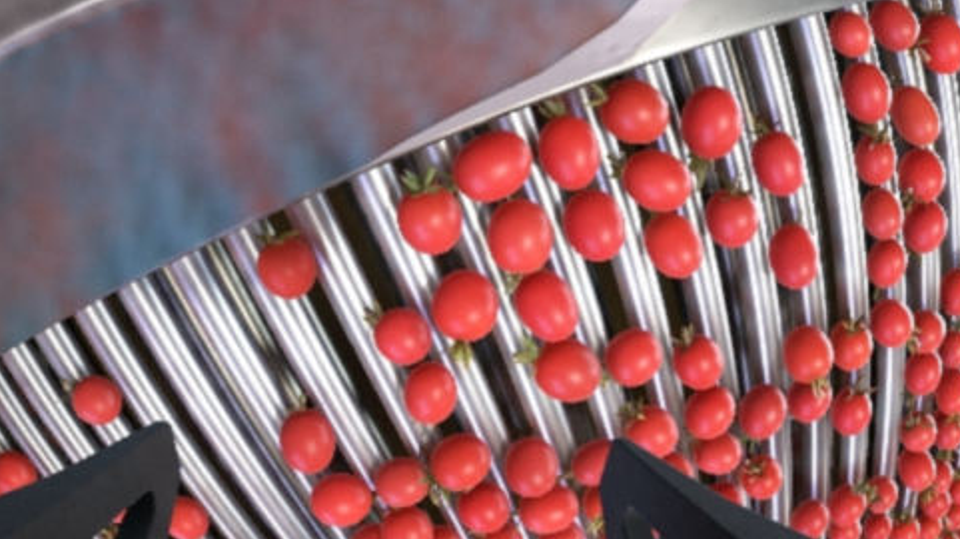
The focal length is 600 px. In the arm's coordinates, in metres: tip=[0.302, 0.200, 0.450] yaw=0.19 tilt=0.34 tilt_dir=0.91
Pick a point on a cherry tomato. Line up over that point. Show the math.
Cherry tomato: pixel (436, 386)
Going straight down, the gripper lands at: (281, 228)
Gap right in the picture ≈ 0.052 m
Gap up in the picture ≈ -0.038 m
Picture right, in the arm's axes = (cos(yaw), sin(yaw)) = (cos(0.19), sin(0.19)) = (0.982, 0.189)
Picture up, in the arm's axes = (-sin(yaw), cos(yaw)) = (-0.189, 0.982)
Move = gap right · picture right + gap up · picture up = 0.052 · (0.982, 0.189) + (-0.038) · (-0.189, 0.982) = (0.058, -0.027) m
New position = tip + move = (0.302, 0.200) + (0.058, -0.027) = (0.360, 0.173) m
Distance to move = √(0.058² + (-0.027)²) = 0.064 m
Lined up to begin with (within 0.02 m)? 0.064 ≥ 0.02, so no
